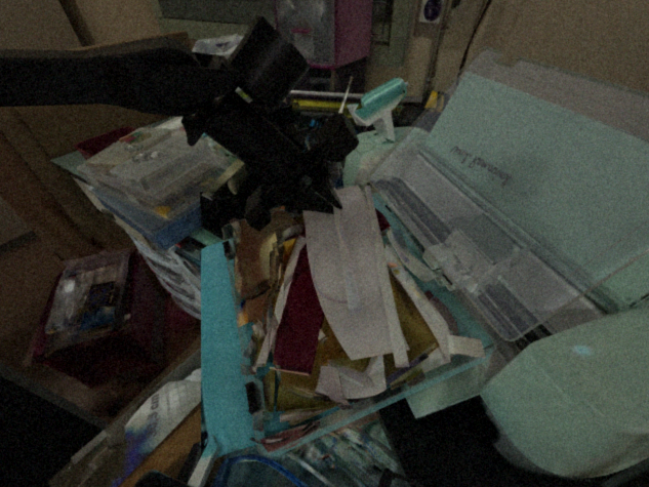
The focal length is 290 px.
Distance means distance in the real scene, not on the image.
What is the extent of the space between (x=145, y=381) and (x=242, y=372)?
1.080 meters

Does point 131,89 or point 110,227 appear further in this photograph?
point 110,227

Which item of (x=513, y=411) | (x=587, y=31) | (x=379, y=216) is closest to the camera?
(x=513, y=411)

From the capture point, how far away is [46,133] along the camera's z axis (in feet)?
2.811

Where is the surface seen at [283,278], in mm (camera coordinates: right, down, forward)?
(-56, 48, 401)

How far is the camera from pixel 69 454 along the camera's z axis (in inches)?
21.79

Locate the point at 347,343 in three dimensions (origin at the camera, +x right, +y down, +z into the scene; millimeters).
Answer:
(25, 110, 320)

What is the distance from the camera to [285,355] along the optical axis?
32.6 cm

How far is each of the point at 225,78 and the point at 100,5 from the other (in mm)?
1783

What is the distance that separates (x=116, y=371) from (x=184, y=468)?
0.996 meters

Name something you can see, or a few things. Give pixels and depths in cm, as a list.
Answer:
- small clear box (150, 173): 51.2 cm
- dark red bin (104, 338): 89.6 cm

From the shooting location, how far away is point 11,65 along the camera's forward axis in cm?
22.7

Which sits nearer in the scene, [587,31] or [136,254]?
[587,31]

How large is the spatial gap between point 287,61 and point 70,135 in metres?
0.973

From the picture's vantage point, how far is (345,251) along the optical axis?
0.370m

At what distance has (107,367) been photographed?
1.010m

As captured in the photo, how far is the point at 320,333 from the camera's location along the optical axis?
33.9 centimetres

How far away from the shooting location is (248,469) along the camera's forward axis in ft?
1.086
